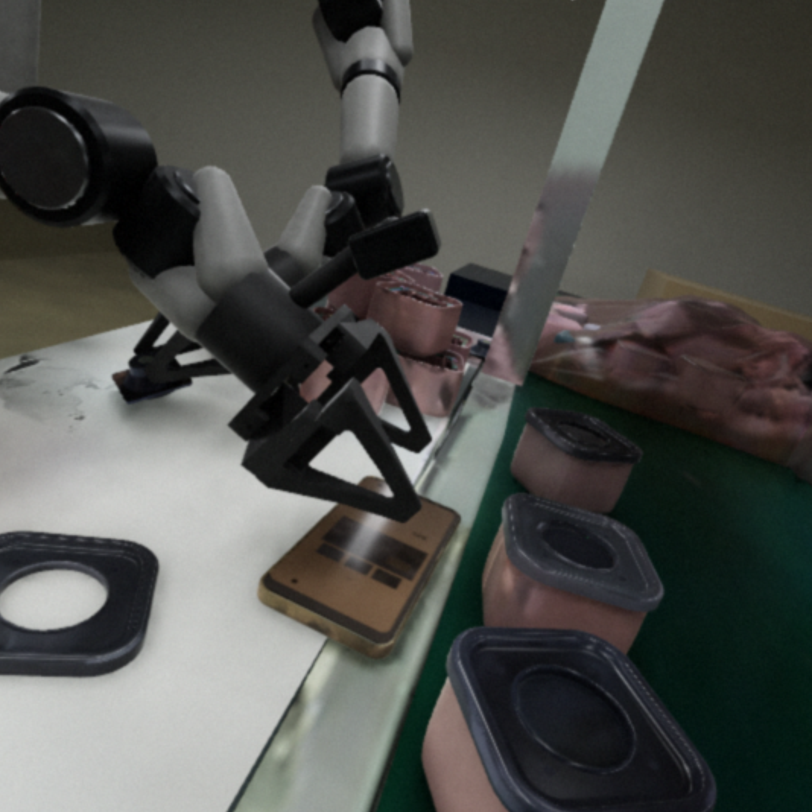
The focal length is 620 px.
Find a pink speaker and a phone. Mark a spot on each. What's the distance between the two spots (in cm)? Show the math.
Pink speaker: pixel (539, 776), depth ≈ 21.2 cm
Phone: pixel (382, 575), depth ≈ 36.7 cm
Gap across the image ≈ 6.4 cm
Depth gap = 36.7 − 21.2 = 15.5 cm
Total distance = √(gap across the image² + depth gap²) = √(6.4² + 15.5²) = 16.8 cm
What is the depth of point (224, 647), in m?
0.30
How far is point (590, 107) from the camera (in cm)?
74.3
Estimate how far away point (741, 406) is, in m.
0.88
